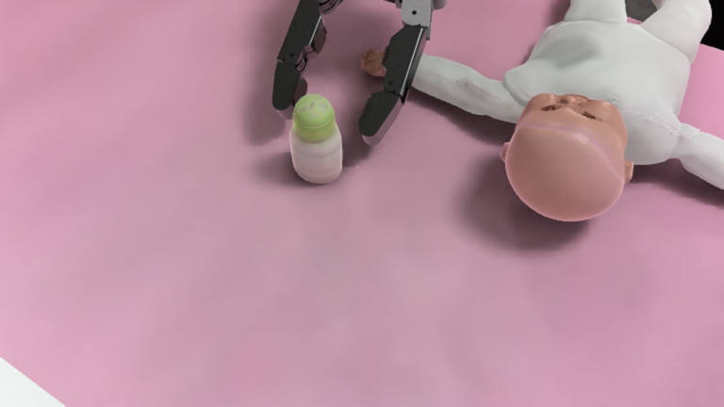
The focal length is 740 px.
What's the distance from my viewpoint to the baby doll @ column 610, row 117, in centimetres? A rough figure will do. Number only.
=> 69
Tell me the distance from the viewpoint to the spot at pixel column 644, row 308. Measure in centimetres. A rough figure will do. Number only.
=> 69
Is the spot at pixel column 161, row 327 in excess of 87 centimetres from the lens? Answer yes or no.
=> No.
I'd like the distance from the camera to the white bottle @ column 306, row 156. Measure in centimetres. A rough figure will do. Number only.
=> 75
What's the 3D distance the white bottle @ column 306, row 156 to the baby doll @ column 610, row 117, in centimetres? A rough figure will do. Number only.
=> 29
